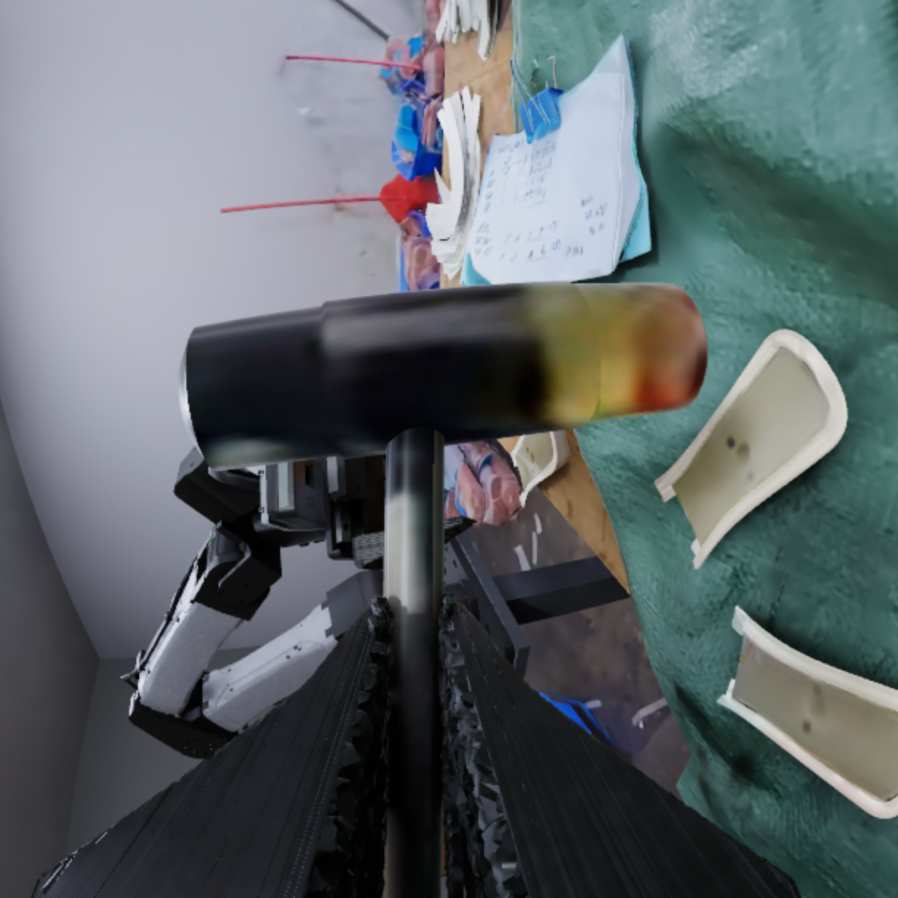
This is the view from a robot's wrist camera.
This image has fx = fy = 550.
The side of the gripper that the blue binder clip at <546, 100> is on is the right.
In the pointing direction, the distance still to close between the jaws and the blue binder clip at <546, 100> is 29 centimetres.
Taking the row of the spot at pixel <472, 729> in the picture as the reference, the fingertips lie above it.
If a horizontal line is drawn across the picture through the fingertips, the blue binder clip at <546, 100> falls above it.
